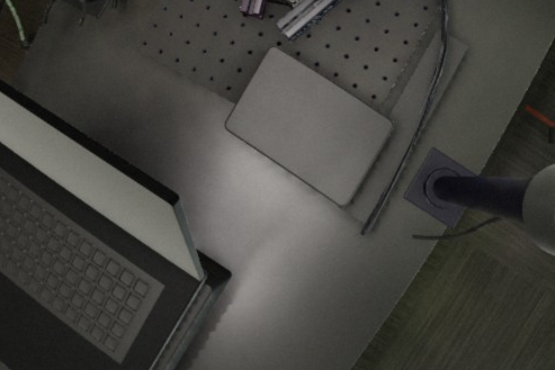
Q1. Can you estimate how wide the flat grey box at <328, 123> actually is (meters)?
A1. 0.109 metres

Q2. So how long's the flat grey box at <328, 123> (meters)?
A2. 0.162 metres

